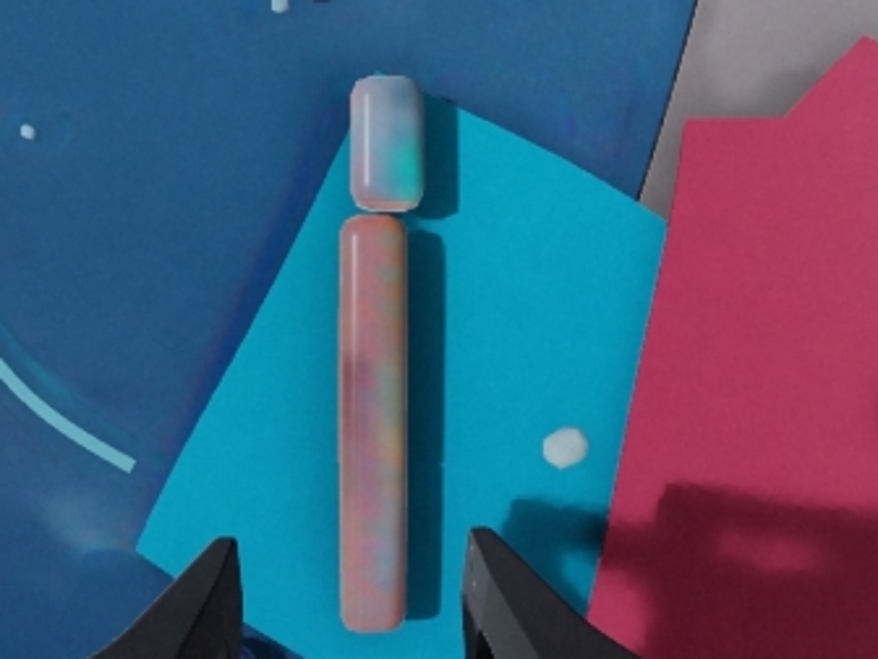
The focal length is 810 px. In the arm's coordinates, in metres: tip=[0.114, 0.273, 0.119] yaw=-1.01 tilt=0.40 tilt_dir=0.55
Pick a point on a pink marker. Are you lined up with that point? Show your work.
Pink marker: pixel (385, 315)
Where the gripper would land: (349, 475)
Offset right in the picture ≈ 0.007 m
Offset up in the picture ≈ 0.033 m
Picture right, in the arm's axes = (cos(yaw), sin(yaw)) = (cos(-1.01), sin(-1.01)) = (0.532, -0.847)
Picture up, in the arm's axes = (-sin(yaw), cos(yaw)) = (0.847, 0.532)
Move = offset right × picture right + offset up × picture up = 0.007 × (0.532, -0.847) + 0.033 × (0.847, 0.532) = (0.032, 0.012) m
Target = tip + move = (0.114, 0.273) + (0.032, 0.012) = (0.146, 0.285) m
Distance to move = √(0.032² + 0.012²) = 0.034 m
Lined up (within 0.02 m)? 0.034 ≥ 0.02, so no
